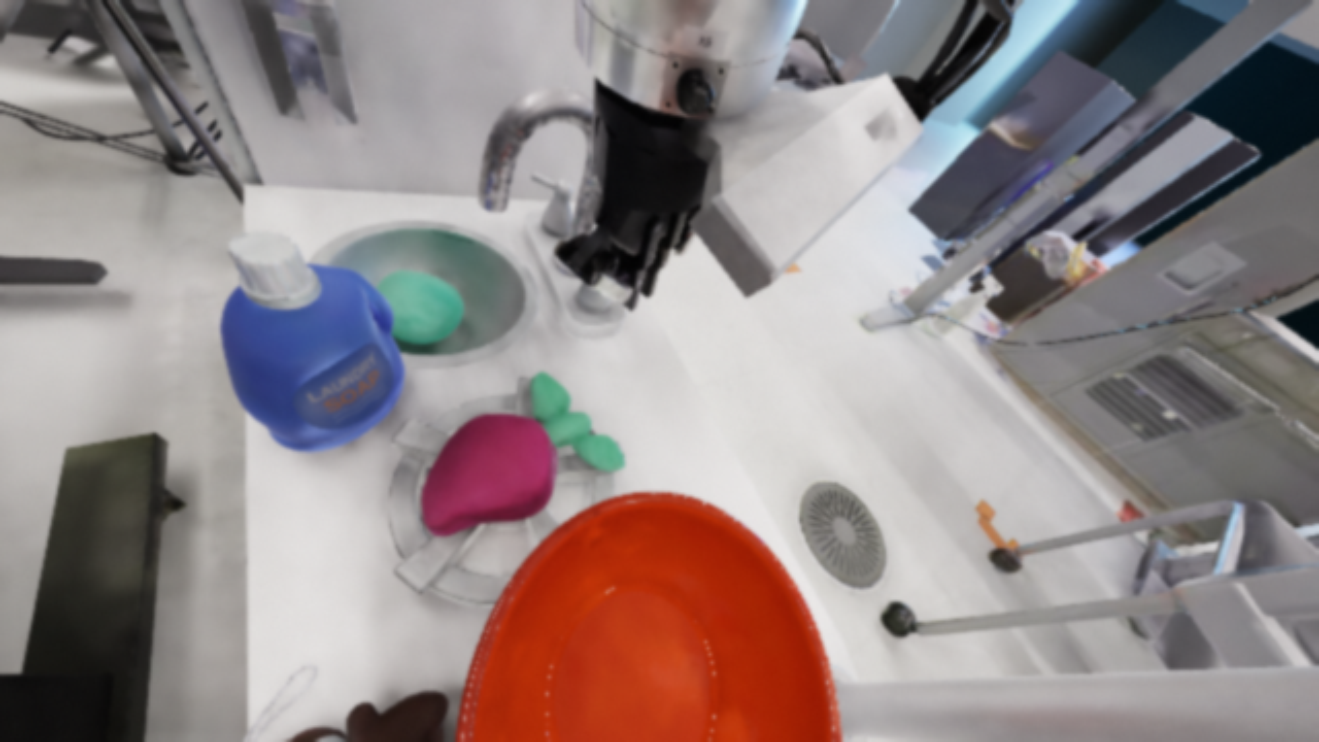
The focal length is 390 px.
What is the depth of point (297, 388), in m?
0.180
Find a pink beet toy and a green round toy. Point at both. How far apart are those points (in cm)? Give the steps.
Pink beet toy: at (493, 456), depth ≈ 20.3 cm
Green round toy: at (427, 320), depth ≈ 32.0 cm
Difference across the image ≈ 13.5 cm
Depth difference = 32.0 − 20.3 = 11.7 cm
Total distance = √(difference across the image² + depth difference²) = √(13.5² + 11.7²) = 17.9 cm
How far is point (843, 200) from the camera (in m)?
0.157
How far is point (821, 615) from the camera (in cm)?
27.9
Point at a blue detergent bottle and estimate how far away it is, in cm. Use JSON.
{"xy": [326, 386], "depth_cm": 19.0}
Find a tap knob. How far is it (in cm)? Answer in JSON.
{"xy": [557, 209], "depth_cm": 36.5}
